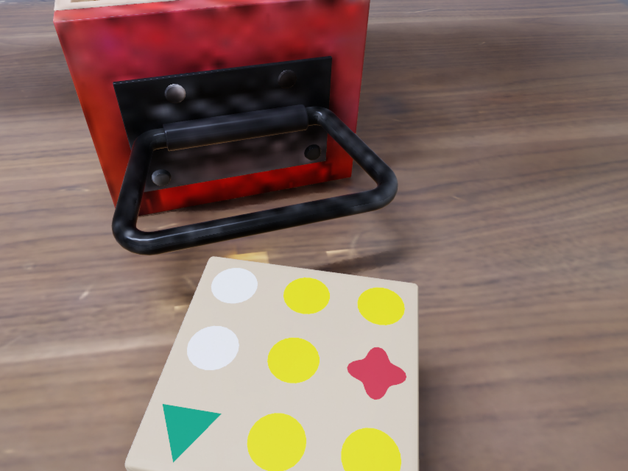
Operator: What's the z-distance of the drawer at [188, 66] from the camera, in mm?
Robot: 185
Operator: What depth would a depth sensor at the camera report for point [554, 314], in mm?
Robot: 193
Operator: Estimate depth: point [413, 399]. Answer in mm.
Robot: 105
Operator: Does the camera see point [315, 463] from a shorter distance than point [607, 454]?
Robot: Yes.
Operator: What's the as-the-crow-flies distance from point [554, 314] to the drawer at [188, 66], in mm?
Robot: 170
Operator: How far back from the lens is point [84, 108], in mm?
Robot: 183
Operator: Estimate depth: point [103, 33]. Answer in mm.
Robot: 167
Operator: What's the range from the camera to point [495, 422], in mm?
Robot: 161
